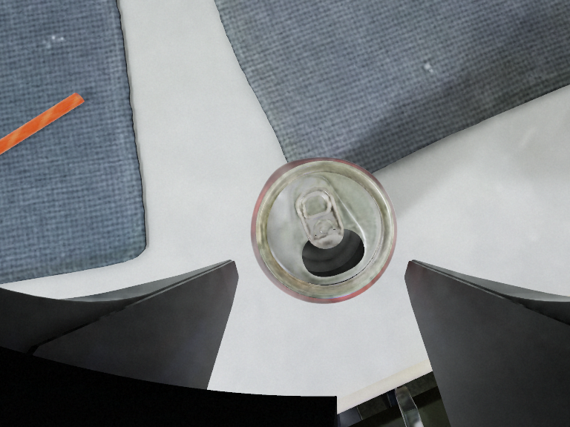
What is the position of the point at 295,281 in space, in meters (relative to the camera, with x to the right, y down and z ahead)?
(0.005, 0.028, 0.127)

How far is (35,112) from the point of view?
26.7 centimetres

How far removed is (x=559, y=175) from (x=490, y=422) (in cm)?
24.6

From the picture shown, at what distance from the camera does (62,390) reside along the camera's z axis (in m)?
0.016

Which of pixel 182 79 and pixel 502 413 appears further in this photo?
pixel 182 79

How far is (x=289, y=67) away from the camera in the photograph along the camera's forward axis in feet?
0.819

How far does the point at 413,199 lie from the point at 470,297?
173mm

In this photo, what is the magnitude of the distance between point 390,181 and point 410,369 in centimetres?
14.6

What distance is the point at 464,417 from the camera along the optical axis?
3.19 inches

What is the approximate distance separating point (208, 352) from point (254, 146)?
176 mm

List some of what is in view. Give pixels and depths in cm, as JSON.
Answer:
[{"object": "drink can", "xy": [298, 245], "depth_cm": 12.6}]

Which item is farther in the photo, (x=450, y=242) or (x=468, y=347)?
(x=450, y=242)

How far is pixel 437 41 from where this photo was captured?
23.9cm

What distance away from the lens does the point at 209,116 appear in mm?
256

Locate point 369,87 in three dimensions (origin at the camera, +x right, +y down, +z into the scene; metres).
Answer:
(0.068, -0.101, 0.242)

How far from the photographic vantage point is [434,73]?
9.35 inches

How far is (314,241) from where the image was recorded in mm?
124

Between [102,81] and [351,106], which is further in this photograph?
[102,81]
